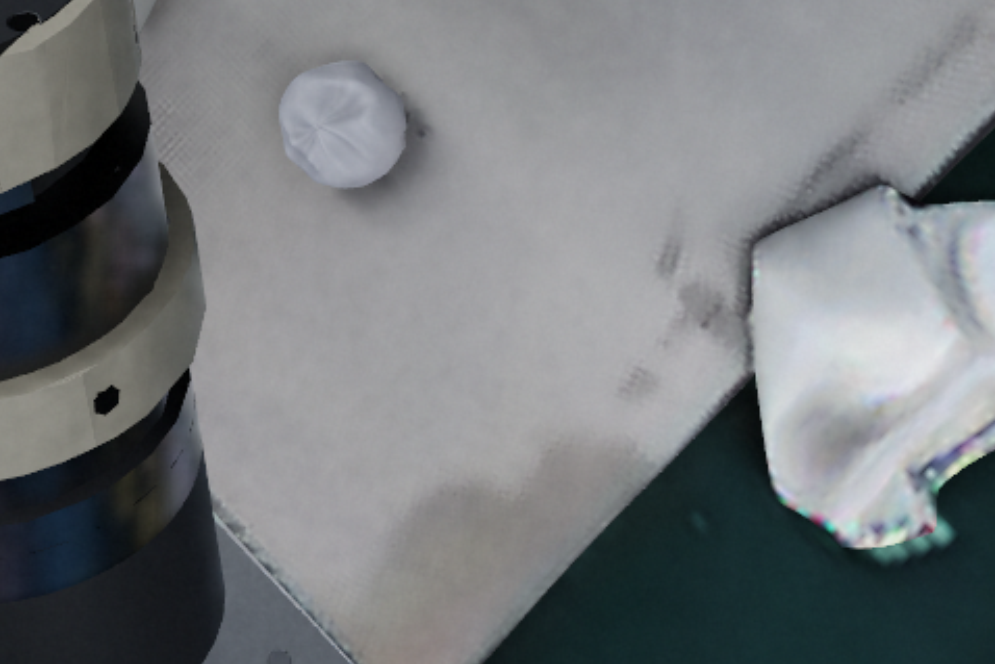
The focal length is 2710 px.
width of the small white wadded cloth at column 346, row 150? Round it. Tell me briefly. 4 centimetres, roughly.
Work out how far the small white wadded cloth at column 346, row 150 is from the small white cloth at column 914, row 348. Round it. Tell me briefly. Best guess: 19 centimetres.
Give me the range from the camera to the small white cloth at column 914, row 348. Round it. Tell me briefly. It's about 83 centimetres away.
What's the camera's distance to the small white wadded cloth at column 346, row 150? Round it. Tell me briefly. That's 84 centimetres.
